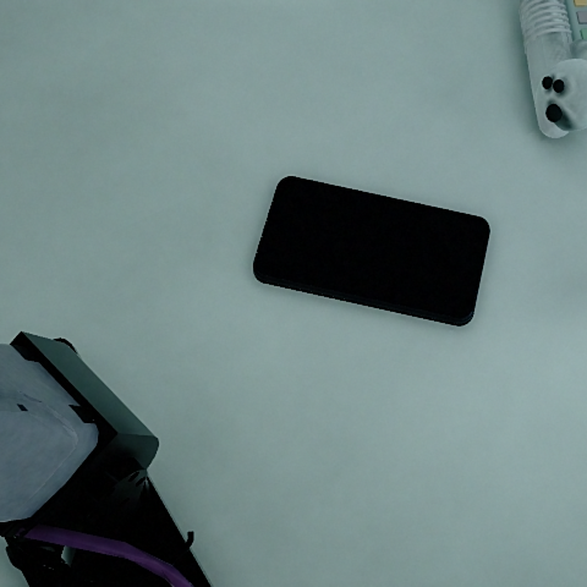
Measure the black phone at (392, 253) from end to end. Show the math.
True size ≈ 15.1 cm
Edge pixels: (264, 225), (481, 274)
Apparent size = √((481 - 264)² + (274 - 225)²) = 222 px
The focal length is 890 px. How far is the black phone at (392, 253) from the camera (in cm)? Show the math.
Depth = focal length · true size / apparent size = 890 · 15.1 / 222 = 60.5 cm
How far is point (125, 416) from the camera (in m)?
0.406
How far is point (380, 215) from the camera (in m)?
0.611
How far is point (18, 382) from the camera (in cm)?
35.0
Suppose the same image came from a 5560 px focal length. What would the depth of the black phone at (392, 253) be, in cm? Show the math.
Depth = focal length · true size / apparent size = 5560 · 15.1 / 222 = 378.2 cm
